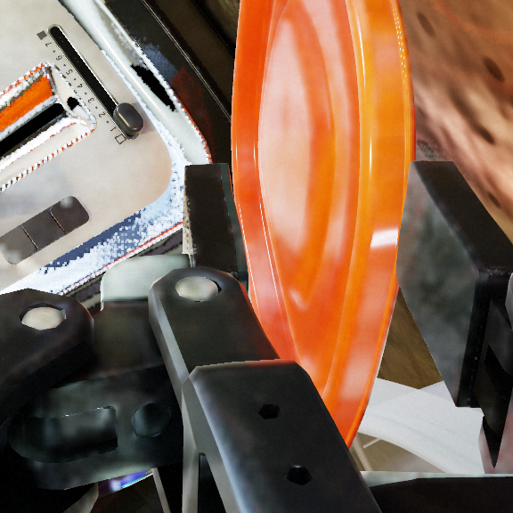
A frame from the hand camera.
How much should the end effector move right or left, up or down, and forward or back to get to the point at (24, 228)? Tell me briefly. -> Shift 0.068 m to the left, 0.113 m down and 0.212 m forward.
How far are the fingers' ends from the point at (184, 92)? Tell me briefly. -> 0.252 m in a straight line.
Along the gripper's forward direction, how far do the fingertips have left to the point at (186, 134)? Tell me briefly. -> Roughly 0.235 m.
How far should you strafe to line up with the point at (186, 134)? Tell me briefly. -> For the point at (186, 134): 0.004 m to the left.
